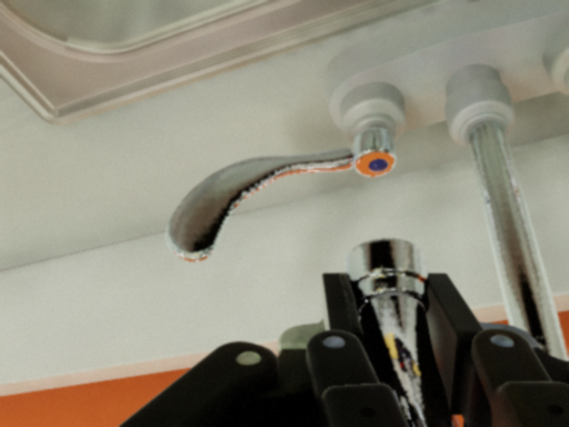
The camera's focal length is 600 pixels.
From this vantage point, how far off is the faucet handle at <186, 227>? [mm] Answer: Its depth is about 286 millimeters.
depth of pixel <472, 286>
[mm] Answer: About 328 millimeters.
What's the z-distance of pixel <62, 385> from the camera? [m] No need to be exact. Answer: Somewhere near 0.42 meters.
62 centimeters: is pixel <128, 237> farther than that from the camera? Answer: no
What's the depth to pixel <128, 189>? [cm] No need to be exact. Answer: I'd say 41 centimeters.
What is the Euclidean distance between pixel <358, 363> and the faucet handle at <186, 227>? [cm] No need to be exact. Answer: They're about 18 centimeters apart.
